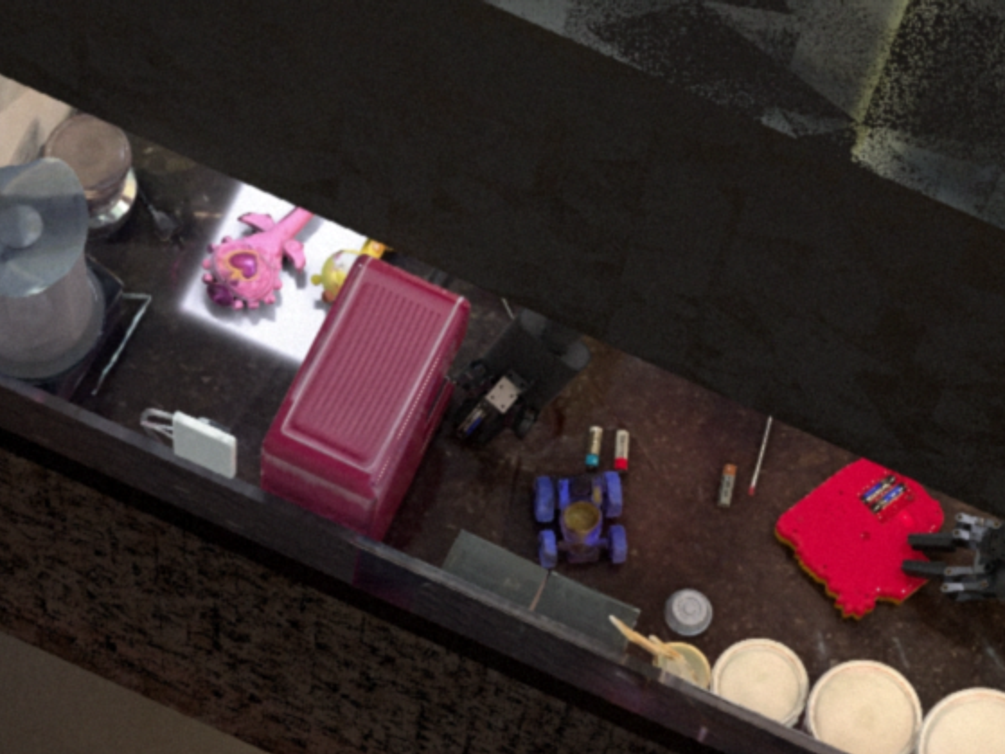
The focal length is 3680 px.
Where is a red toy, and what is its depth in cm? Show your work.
Pixel: (862, 569)
Opposite edges: (814, 581), (924, 491)
Apparent size = √((924 − 814)² + (581 − 491)²) = 142 px
Physical size ≈ 17.0 cm
Depth = focal length × physical size / apparent size = 3680 × 17.0 / 142 = 440.6 cm
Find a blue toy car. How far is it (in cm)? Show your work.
Pixel: (585, 502)
Opposite edges: (576, 473), (582, 561)
Apparent size = √((582 − 576)² + (561 − 473)²) = 88 px
Physical size ≈ 10.2 cm
Depth = focal length × physical size / apparent size = 3680 × 10.2 / 88 = 426.5 cm
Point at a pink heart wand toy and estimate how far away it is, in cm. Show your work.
Pixel: (252, 278)
Opposite edges: (203, 266), (303, 255)
Apparent size = √((303 − 203)² + (266 − 255)²) = 101 px
Physical size ≈ 11.9 cm
Depth = focal length × physical size / apparent size = 3680 × 11.9 / 101 = 433.6 cm
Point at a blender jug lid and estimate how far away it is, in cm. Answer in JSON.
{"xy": [45, 229], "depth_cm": 393.3}
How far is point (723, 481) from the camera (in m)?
4.318
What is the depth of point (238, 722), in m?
4.984
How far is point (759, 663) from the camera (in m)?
4.157
